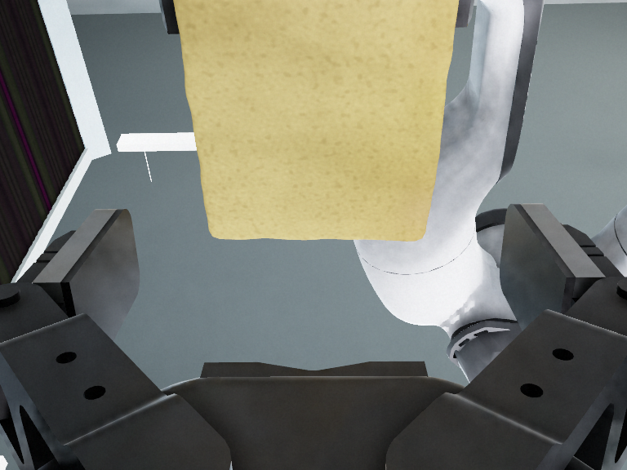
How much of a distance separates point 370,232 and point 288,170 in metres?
0.033

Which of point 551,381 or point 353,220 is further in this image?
point 353,220

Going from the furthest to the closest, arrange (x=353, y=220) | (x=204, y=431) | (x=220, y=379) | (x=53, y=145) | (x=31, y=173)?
(x=53, y=145)
(x=31, y=173)
(x=353, y=220)
(x=220, y=379)
(x=204, y=431)

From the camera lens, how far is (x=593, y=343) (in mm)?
80

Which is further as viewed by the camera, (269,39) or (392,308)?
(392,308)

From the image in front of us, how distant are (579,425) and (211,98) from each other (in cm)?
11.3

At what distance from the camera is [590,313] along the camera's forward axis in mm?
96

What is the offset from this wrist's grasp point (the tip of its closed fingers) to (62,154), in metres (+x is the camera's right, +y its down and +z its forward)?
(-0.574, -0.183, 1.290)

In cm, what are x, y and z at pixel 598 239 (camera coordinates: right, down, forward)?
(26.4, 0.4, 59.1)

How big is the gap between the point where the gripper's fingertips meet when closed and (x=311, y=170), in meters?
0.023

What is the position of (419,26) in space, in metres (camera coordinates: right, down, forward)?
(0.023, -0.046, 0.139)

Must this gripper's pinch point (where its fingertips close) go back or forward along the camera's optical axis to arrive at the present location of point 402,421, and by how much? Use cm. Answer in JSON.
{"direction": "back", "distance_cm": 7.6}

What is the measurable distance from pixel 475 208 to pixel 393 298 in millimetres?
119

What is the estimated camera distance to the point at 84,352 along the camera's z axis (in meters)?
0.080

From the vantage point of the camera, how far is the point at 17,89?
4.069ft

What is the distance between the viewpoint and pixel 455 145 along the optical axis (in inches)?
18.86

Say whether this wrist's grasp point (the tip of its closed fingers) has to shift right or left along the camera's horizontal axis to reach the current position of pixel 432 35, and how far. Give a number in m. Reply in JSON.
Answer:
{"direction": "right", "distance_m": 0.025}

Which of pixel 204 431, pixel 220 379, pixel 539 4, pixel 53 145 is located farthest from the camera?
pixel 53 145

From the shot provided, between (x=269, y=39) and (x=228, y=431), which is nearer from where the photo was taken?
(x=228, y=431)

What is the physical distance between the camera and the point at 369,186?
17.2 centimetres

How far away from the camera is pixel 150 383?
0.074 m

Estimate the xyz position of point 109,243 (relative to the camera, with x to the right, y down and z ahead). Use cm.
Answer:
(-4.2, 0.2, 13.0)

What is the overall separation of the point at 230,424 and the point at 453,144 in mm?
430

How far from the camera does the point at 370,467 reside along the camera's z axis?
0.070 meters

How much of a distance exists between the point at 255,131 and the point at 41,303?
75mm

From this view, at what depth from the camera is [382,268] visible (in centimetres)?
54.9

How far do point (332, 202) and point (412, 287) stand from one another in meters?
0.391
